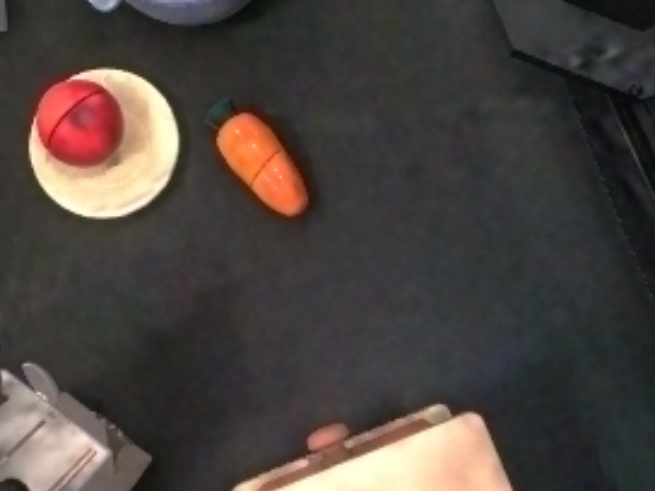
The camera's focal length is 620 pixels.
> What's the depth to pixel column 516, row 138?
0.426 m
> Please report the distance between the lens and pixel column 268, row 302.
0.409 m
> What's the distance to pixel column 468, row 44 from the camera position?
0.440 m
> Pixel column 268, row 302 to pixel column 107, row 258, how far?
0.112 m
